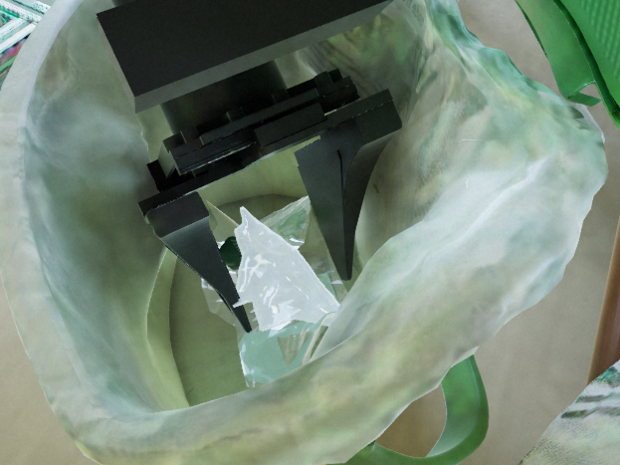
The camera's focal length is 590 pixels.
1. Taking the spot at pixel (351,70) as the closer one, how much farther is the spot at pixel (13,5)?
(A) 30 inches
(B) 19 inches
(C) 8 inches
(D) 12 inches
B
2. Which lies at a shorter distance from the camera: the spot at pixel (197,143) or the spot at pixel (12,349)?
(A) the spot at pixel (197,143)
(B) the spot at pixel (12,349)
A
3. Give the depth of the spot at pixel (137,142) relative to the camera.
(A) 12 inches
(B) 3 inches
(C) 5 inches
A
4. How far from the camera would you say the spot at pixel (243,311) is?
(A) 12 inches
(B) 25 inches
A
5. The spot at pixel (27,95) — depth?
(A) 10 inches
(B) 40 inches
(C) 25 inches
(D) 16 inches
A
